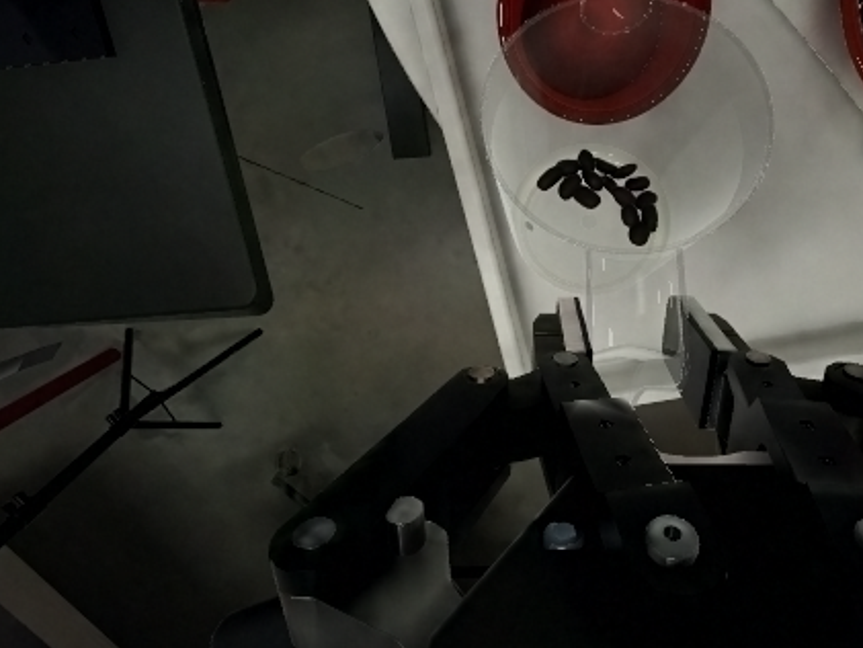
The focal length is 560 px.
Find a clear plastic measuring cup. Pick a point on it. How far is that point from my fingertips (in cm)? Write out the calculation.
Where the fingertips would meet: at (622, 329), depth ≈ 16.8 cm
Clear plastic measuring cup: at (572, 70), depth ≈ 19.3 cm
Forward = object depth − fingertip depth = 19.3 − 16.8 = 2.5 cm
Right of the fingertips ≈ -1.2 cm
Down from the fingertips ≈ -8.8 cm
Total distance = √(forward² + right² + down²) = √(2.5² + (-1.2)² + (-8.8)²) = 9.2 cm
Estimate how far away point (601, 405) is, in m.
0.098
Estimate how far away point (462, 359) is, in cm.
123.8
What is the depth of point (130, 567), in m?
1.566
